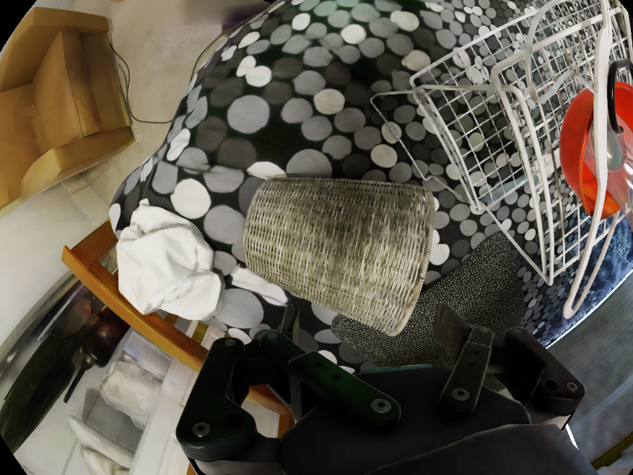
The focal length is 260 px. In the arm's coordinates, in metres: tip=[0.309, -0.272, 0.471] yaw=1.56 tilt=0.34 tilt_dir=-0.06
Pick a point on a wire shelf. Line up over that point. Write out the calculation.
Wire shelf: at (532, 185)
Where the gripper would land: (342, 168)
Gap right in the image ≈ 0.144 m
Gap up in the image ≈ 0.084 m (measured parallel to the ground, though from here the point appears below the landing spot)
Image right, in the arm's axes = (cos(yaw), sin(yaw)) = (cos(1.56), sin(1.56)) = (0.011, 1.000)
Image up, in the arm's axes = (-sin(yaw), cos(yaw)) = (-1.000, 0.011)
Move = gap right * image right + gap up * image up = 0.144 * (0.011, 1.000) + 0.084 * (-1.000, 0.011) = (-0.082, 0.145) m
Target = tip + move = (0.309, -0.272) + (-0.082, 0.145) = (0.227, -0.127) m
Distance to move = sqrt((-0.082)^2 + 0.145^2) = 0.167 m
Lined up to begin with (within 0.02 m)? 0.167 >= 0.02, so no
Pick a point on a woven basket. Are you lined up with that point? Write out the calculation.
Woven basket: at (360, 281)
Where the gripper would land: (342, 168)
Gap right in the image ≈ 0.022 m
Gap up in the image ≈ -0.100 m
Image right, in the arm's axes = (cos(yaw), sin(yaw)) = (cos(1.56), sin(1.56)) = (0.011, 1.000)
Image up, in the arm's axes = (-sin(yaw), cos(yaw)) = (-1.000, 0.011)
Move = gap right * image right + gap up * image up = 0.022 * (0.011, 1.000) + (-0.100) * (-1.000, 0.011) = (0.100, 0.021) m
Target = tip + move = (0.309, -0.272) + (0.100, 0.021) = (0.409, -0.251) m
Distance to move = sqrt(0.100^2 + 0.021^2) = 0.102 m
Lined up (within 0.02 m)? 0.102 >= 0.02, so no
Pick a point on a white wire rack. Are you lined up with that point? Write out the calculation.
White wire rack: at (466, 177)
Where the gripper would land: (342, 168)
Gap right in the image ≈ 0.186 m
Gap up in the image ≈ 0.040 m (measured parallel to the ground, though from here the point appears below the landing spot)
Image right, in the arm's axes = (cos(yaw), sin(yaw)) = (cos(1.56), sin(1.56)) = (0.011, 1.000)
Image up, in the arm's axes = (-sin(yaw), cos(yaw)) = (-1.000, 0.011)
Move = gap right * image right + gap up * image up = 0.186 * (0.011, 1.000) + 0.040 * (-1.000, 0.011) = (-0.038, 0.186) m
Target = tip + move = (0.309, -0.272) + (-0.038, 0.186) = (0.271, -0.086) m
Distance to move = sqrt((-0.038)^2 + 0.186^2) = 0.190 m
Lined up (within 0.02 m)? 0.190 >= 0.02, so no
